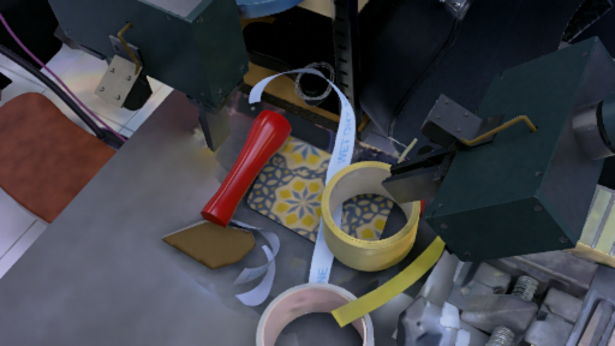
The red tool handle @ (x=269, y=133) appears at a camera distance of 68.5 centimeters.
The yellow masking tape roll @ (x=348, y=251) appears at a camera distance of 60.1 centimeters.
The distance from the camera to the white tape roll @ (x=284, y=302) is 57.2 centimeters.
Measured from the camera, the spot at pixel (x=288, y=173) is 69.5 centimeters away.
The distance between the camera and the spot at pixel (x=496, y=198) comes out to 39.8 centimeters.
Measured point to point, the red tool handle @ (x=269, y=133) and the yellow masking tape roll @ (x=348, y=251) are 15.5 centimeters apart.
The spot at pixel (x=109, y=16) has a depth from the camera of 47.7 centimeters.
The spot at pixel (x=604, y=184) appears at a camera distance of 129.3 centimeters.
